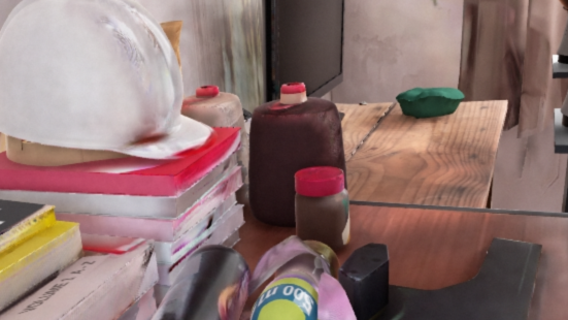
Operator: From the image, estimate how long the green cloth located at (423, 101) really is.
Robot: Somewhere around 14.3 cm.
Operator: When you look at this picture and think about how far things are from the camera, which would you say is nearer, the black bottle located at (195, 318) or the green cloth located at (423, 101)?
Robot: The black bottle is in front.
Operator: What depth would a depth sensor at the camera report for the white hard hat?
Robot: About 71.4 cm.
